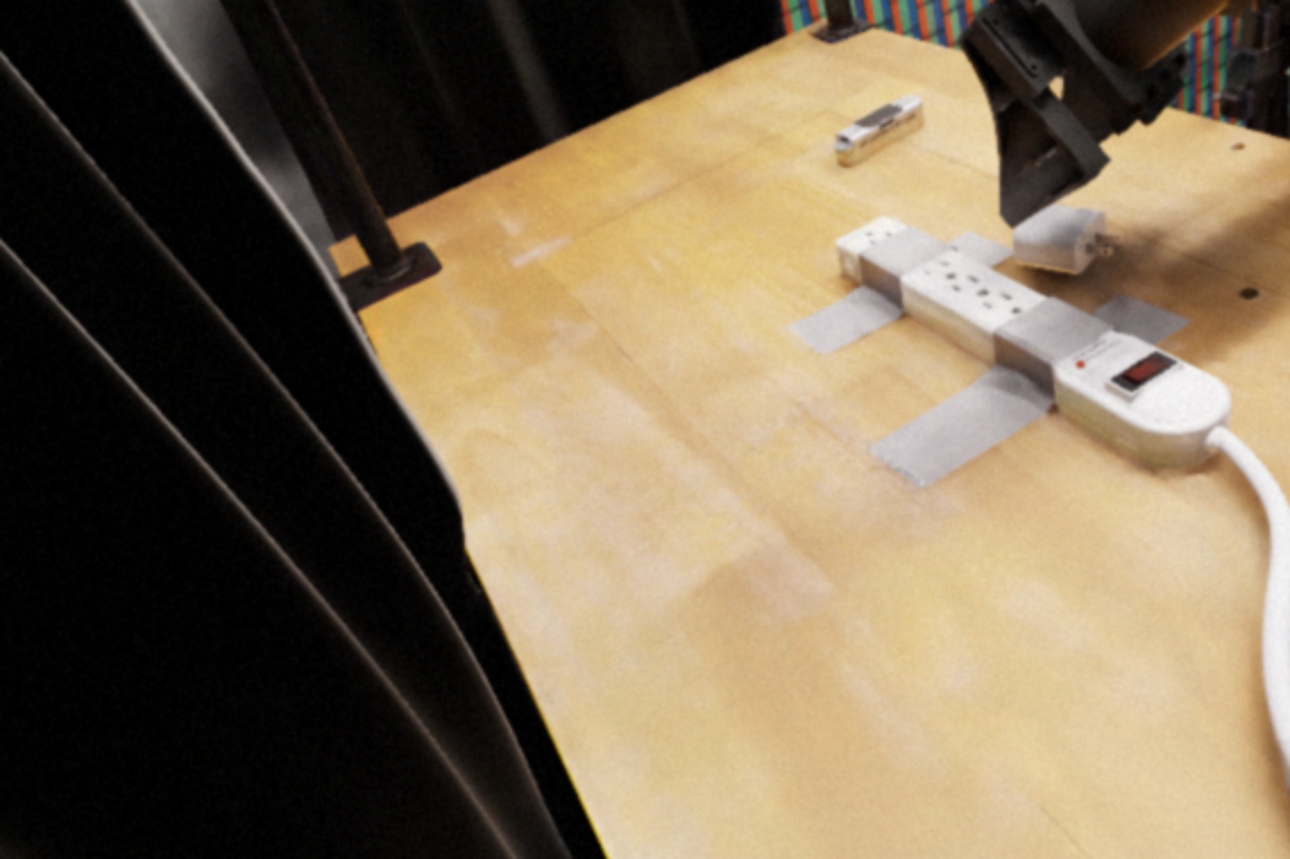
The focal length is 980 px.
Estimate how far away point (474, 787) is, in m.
0.356
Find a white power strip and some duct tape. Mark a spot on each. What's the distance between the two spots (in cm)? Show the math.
White power strip: at (1175, 400), depth ≈ 45.9 cm
Duct tape: at (1010, 381), depth ≈ 53.7 cm
Difference in the image plane ≈ 5.7 cm
Depth difference = 53.7 - 45.9 = 7.8 cm
Total distance = sqrt(difference in the image plane^2 + depth difference^2) = sqrt(5.7^2 + 7.8^2) = 9.7 cm
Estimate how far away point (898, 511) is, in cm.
49.6
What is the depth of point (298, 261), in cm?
39.5
